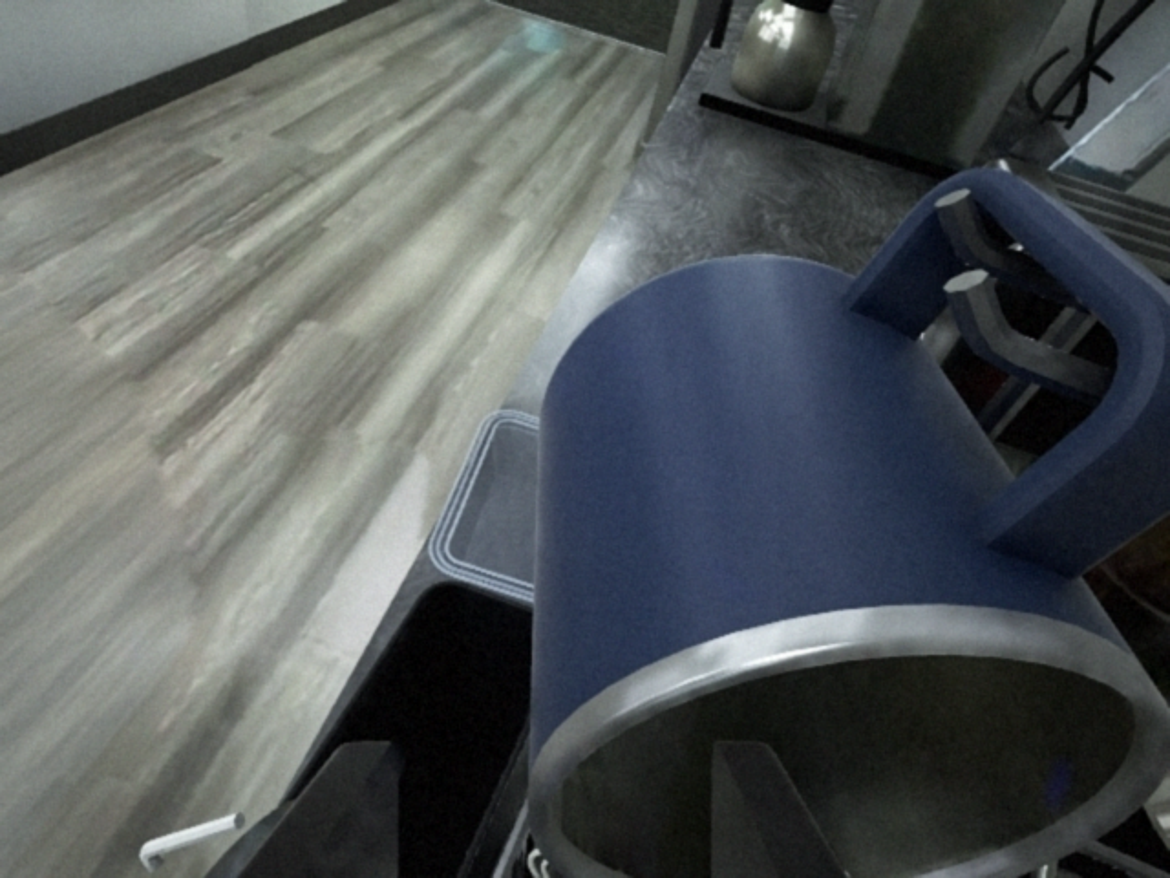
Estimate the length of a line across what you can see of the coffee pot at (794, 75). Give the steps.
Actual size ~ 14.8 cm
Edges: (742, 36), (829, 63)
Size in pixels = sqrt((829 - 742)**2 + (63 - 36)**2) = 91 px
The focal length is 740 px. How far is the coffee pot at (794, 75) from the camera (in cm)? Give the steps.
Distance = focal length * actual size / size in pixels = 740 * 14.8 / 91 = 120.4 cm
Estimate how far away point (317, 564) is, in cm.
138.1
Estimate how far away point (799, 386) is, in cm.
11.3
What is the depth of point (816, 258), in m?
0.908
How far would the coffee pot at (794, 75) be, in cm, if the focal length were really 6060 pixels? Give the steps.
Distance = focal length * actual size / size in pixels = 6060 * 14.8 / 91 = 985.6 cm
